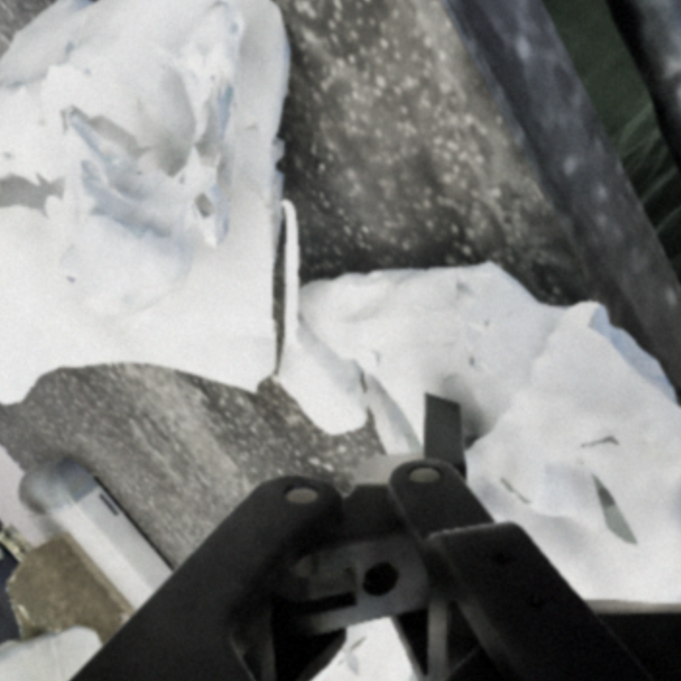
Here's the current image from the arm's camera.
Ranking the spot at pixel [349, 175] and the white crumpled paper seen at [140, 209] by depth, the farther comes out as the spot at pixel [349, 175].
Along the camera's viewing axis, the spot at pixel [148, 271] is 16 centimeters out.
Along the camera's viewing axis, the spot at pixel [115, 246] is 16 centimeters out.
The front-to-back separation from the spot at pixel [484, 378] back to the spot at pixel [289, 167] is 8 centimeters.
